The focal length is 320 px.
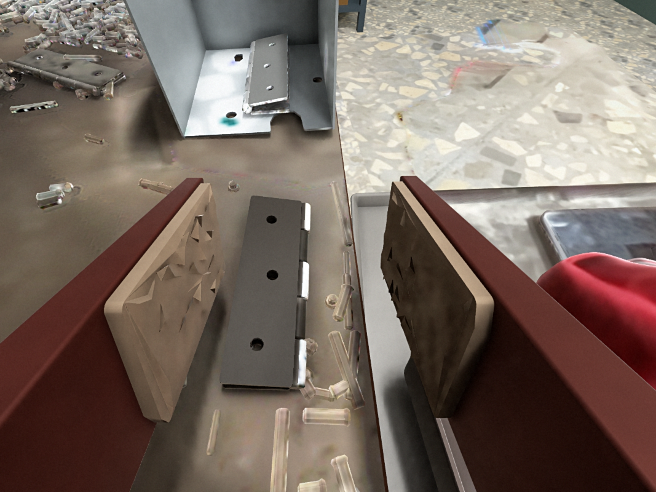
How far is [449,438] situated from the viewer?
0.191 metres

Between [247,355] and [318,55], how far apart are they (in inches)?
6.07

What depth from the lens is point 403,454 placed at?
0.212 m

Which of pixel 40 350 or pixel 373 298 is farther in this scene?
pixel 373 298

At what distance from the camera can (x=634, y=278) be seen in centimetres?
13.3

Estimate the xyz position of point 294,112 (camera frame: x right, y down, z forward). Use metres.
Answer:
(-0.015, -0.058, 0.138)

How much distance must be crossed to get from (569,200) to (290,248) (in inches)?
14.70

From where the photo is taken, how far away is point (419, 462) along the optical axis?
21.1 centimetres

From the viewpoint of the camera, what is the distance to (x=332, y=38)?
10.8 cm

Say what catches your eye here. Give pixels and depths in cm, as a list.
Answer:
- dark grey metal hinge (276,238): 9.6 cm
- silver metal hinge (263,57): 15.0 cm

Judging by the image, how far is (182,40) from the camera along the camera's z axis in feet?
0.436

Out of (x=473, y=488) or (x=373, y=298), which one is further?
(x=373, y=298)

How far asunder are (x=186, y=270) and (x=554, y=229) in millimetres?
357

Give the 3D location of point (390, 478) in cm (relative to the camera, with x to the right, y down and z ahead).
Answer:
(3.8, 14.8, 20.5)

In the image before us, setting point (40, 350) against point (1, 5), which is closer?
point (40, 350)

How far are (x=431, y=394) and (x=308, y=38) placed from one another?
0.596 feet

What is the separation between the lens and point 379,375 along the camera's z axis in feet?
0.786

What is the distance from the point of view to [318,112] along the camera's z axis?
5.38 inches
